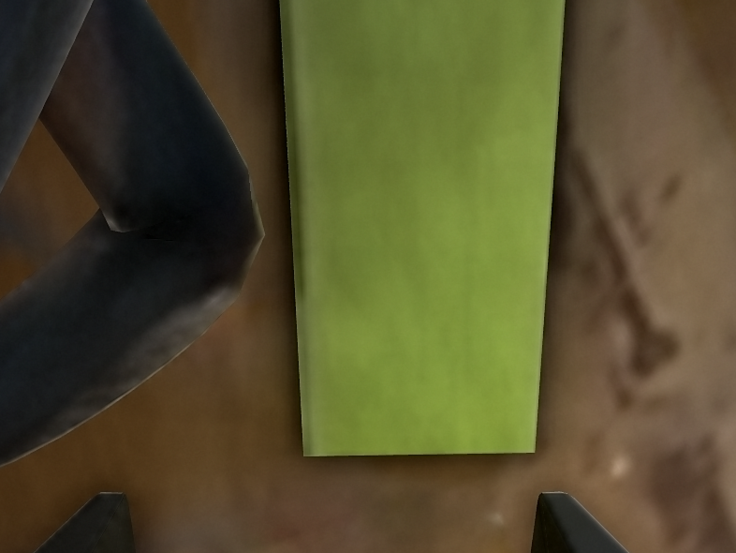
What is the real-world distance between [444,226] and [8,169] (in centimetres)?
5.0

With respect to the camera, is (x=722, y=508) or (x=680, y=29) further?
(x=722, y=508)

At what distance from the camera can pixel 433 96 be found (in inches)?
3.51

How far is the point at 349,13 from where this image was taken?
0.086 meters

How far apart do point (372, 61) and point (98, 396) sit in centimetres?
4.0

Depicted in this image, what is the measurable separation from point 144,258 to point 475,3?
0.122 ft

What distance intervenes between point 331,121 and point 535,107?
0.019m

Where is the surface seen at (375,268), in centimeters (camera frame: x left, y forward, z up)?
(-0.1, 9.7, 0.1)

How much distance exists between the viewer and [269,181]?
3.91 inches

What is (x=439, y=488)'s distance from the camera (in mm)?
116

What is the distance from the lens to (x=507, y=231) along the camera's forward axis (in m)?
0.095

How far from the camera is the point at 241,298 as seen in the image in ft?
0.345

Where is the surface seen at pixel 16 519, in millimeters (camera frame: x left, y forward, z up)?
(43, 118, -30)

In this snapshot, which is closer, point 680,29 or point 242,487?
point 680,29

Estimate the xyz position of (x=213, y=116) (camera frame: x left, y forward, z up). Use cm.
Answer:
(1.4, 8.5, 1.4)

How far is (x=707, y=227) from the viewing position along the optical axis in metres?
0.102

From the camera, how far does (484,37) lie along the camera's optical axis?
0.087 m

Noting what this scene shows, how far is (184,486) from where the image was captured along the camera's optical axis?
0.381ft

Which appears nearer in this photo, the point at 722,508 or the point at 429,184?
the point at 429,184

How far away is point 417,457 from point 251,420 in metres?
0.020
